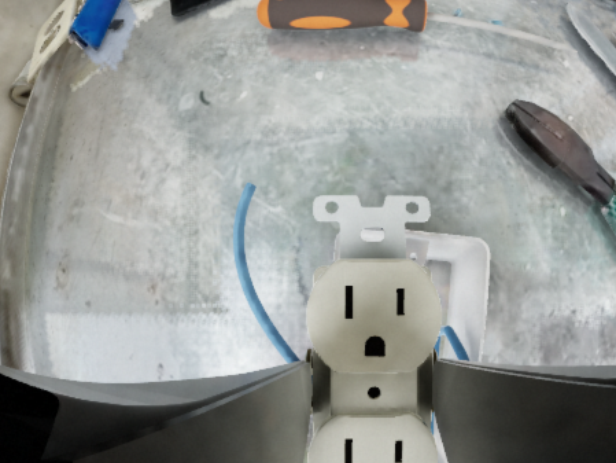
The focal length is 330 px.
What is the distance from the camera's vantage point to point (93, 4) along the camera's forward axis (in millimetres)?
222

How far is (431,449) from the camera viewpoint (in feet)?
0.217

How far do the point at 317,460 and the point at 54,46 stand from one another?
0.373m

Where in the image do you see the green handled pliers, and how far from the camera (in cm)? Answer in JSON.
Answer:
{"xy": [589, 172], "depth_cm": 13.8}

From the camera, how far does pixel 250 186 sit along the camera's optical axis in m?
0.122

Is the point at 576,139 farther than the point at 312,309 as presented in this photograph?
Yes

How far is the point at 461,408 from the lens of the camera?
0.056 metres

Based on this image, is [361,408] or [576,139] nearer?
[361,408]

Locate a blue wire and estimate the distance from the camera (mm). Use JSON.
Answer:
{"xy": [246, 278], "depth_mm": 112}

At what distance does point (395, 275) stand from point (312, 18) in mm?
178

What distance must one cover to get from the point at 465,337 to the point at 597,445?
4.38 inches

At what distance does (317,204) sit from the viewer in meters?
0.093

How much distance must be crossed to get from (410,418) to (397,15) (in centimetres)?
21.0

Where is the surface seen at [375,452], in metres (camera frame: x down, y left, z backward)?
(0.055, -0.015, -0.068)

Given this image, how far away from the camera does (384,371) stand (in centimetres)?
7.3

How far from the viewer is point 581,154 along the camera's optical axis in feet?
0.460

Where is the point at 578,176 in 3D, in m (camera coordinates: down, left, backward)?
(-0.034, -0.149, -0.139)

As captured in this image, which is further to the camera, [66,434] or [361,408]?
[361,408]

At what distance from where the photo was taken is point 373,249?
0.288 ft
